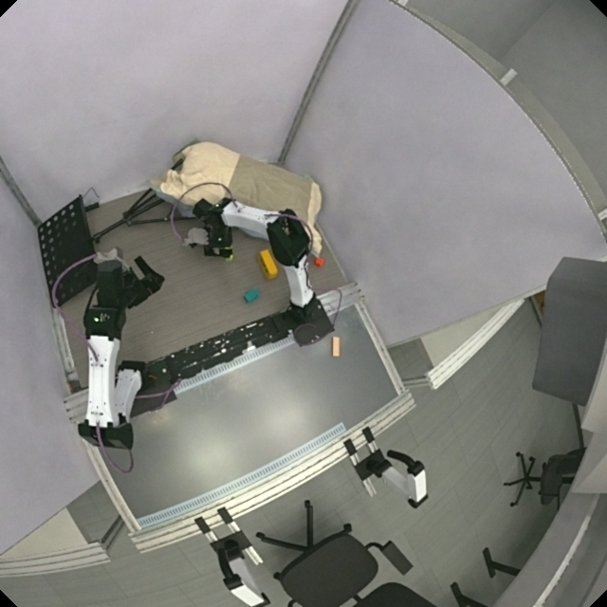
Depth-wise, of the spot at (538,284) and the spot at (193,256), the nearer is the spot at (538,284).
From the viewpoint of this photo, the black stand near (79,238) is 82.3 centimeters away.
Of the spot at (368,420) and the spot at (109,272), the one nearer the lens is the spot at (109,272).
